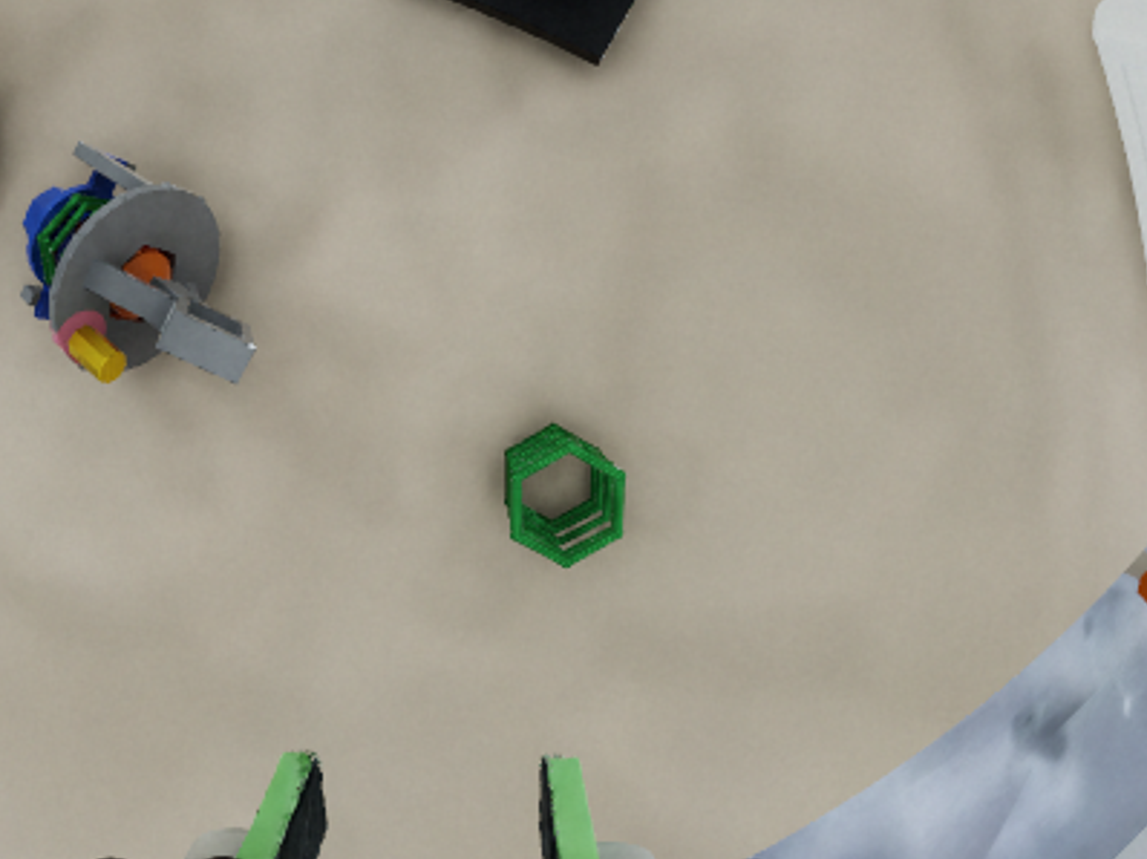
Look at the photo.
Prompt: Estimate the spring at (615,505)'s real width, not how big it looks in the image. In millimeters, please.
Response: 34

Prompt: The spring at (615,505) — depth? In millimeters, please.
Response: 181

